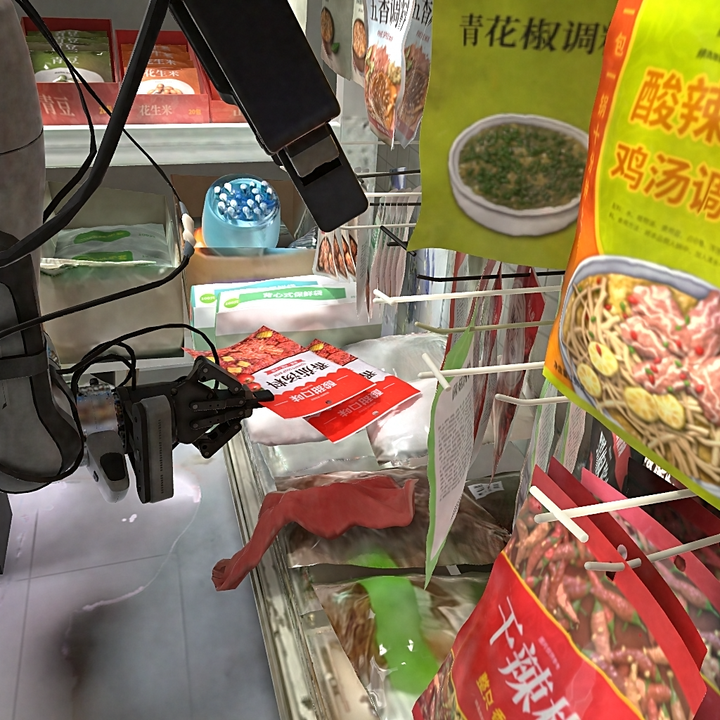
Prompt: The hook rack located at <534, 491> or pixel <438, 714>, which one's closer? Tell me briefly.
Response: The hook rack located at <534, 491>, it seems.

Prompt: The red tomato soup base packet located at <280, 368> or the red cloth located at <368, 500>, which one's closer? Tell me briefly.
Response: The red cloth, it seems.

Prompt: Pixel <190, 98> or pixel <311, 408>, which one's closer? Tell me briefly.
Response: Pixel <311, 408>, it seems.

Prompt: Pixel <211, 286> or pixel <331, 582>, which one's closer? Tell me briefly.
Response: Pixel <331, 582>, it seems.

